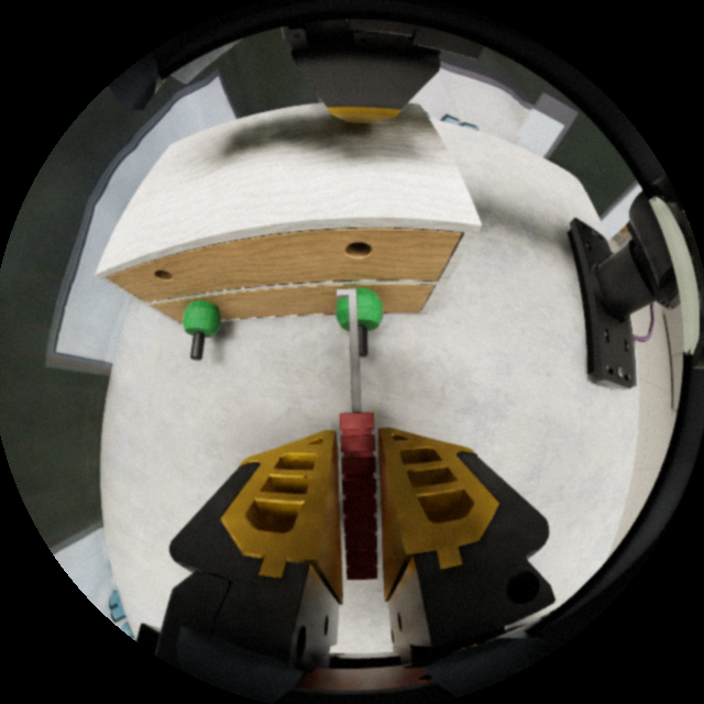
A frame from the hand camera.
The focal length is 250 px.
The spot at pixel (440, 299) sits eighteen centimetres from the camera.
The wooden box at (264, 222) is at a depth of nine centimetres.
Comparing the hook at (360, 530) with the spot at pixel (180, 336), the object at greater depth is the spot at pixel (180, 336).
